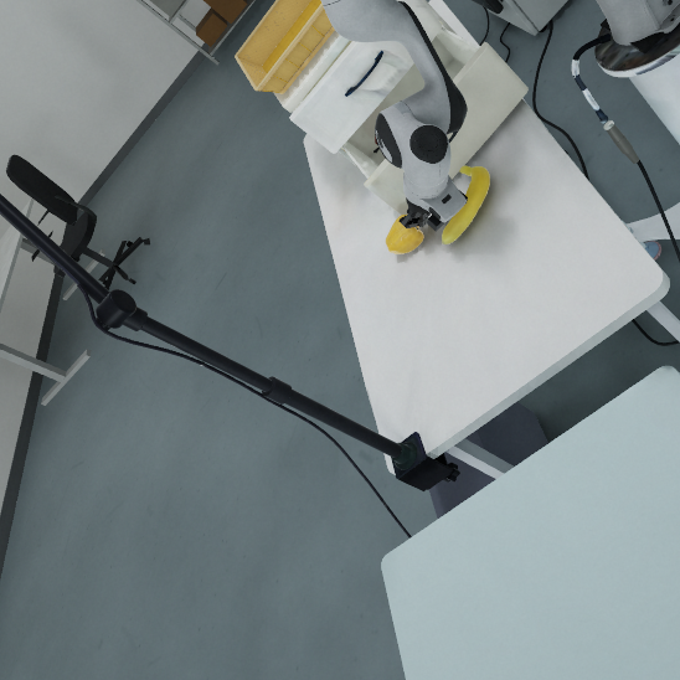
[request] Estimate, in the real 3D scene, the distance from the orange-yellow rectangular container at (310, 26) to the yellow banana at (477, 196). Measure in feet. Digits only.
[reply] 1.8
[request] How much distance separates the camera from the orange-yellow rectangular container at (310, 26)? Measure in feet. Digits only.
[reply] 5.2
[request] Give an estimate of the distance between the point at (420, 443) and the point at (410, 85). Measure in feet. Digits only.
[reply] 3.3
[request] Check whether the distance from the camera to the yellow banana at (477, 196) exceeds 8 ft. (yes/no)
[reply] No
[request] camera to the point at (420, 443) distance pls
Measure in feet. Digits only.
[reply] 4.3
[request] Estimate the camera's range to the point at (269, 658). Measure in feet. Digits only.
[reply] 8.1
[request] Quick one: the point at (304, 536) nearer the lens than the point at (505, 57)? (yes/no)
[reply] Yes
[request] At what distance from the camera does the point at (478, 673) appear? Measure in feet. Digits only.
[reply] 3.4
